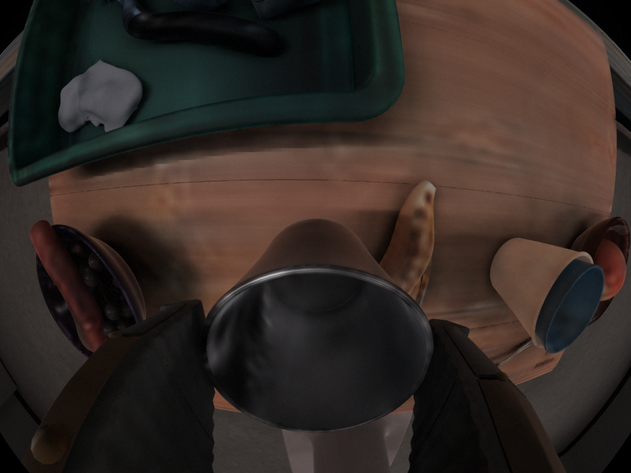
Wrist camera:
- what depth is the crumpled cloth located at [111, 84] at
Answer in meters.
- The depth is 0.149 meters.
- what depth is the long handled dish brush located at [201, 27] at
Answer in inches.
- I'd estimate 5.4 inches.
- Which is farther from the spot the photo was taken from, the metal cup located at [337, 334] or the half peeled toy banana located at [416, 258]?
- It's the half peeled toy banana.
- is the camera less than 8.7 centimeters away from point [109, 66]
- no
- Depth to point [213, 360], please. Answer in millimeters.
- Approximately 73 millimeters.
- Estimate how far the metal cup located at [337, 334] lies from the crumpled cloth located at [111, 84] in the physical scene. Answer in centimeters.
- Around 27.3 centimeters.
